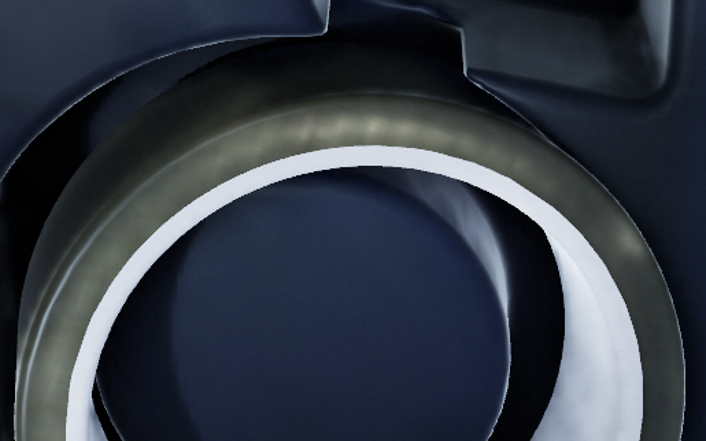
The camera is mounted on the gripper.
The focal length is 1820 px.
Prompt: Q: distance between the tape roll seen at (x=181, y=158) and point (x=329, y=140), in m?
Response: 0.010

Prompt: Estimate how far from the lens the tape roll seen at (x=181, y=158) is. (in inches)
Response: 5.0

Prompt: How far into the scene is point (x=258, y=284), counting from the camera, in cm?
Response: 13.9

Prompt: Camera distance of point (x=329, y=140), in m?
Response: 0.128

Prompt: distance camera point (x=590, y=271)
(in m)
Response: 0.135

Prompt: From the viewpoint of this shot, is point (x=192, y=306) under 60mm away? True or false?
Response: False.

